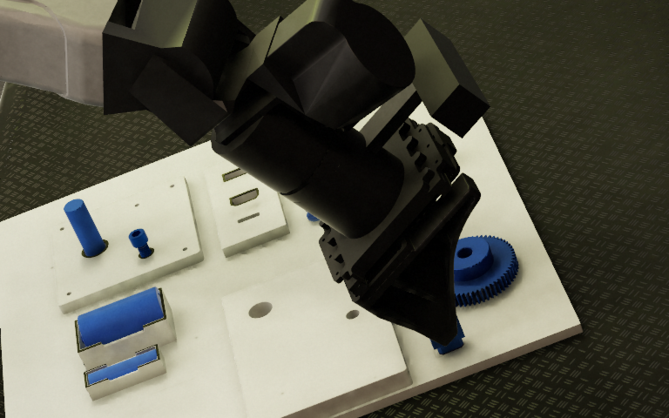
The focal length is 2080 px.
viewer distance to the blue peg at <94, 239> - 153 centimetres
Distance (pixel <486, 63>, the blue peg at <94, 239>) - 33 centimetres
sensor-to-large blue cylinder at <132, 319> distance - 143 centimetres
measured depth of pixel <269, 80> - 117 centimetres
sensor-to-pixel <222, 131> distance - 121 centimetres
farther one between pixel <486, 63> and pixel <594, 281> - Pixel <486, 63>
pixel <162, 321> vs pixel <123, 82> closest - Pixel <123, 82>
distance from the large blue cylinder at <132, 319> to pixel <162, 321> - 2 centimetres
